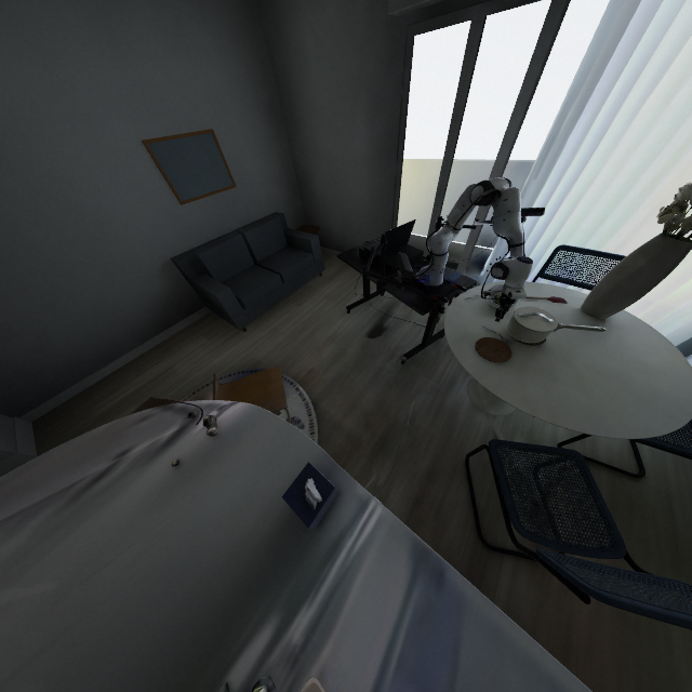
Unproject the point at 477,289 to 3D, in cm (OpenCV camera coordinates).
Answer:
(99.1, -42.8, 152.8)

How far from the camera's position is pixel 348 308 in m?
2.55

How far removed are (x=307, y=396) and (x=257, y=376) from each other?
694 millimetres

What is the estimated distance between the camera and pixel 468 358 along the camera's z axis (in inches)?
45.58

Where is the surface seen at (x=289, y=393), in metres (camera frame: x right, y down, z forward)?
(-0.549, 0.455, 1.962)

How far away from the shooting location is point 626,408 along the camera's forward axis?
0.91m

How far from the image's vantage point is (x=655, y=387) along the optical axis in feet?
3.12

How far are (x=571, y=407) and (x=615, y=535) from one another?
1.838 feet

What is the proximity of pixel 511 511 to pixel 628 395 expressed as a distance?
76.9 centimetres

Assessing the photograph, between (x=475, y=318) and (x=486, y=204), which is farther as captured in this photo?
(x=475, y=318)

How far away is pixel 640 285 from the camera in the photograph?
3.405 feet

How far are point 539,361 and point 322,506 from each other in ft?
4.22

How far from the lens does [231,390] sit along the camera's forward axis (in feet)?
4.20

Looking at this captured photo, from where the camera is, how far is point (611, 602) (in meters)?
0.54

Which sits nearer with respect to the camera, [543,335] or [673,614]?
[673,614]

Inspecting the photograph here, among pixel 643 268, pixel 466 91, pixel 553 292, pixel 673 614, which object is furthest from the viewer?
pixel 466 91

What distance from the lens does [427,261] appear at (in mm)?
1867
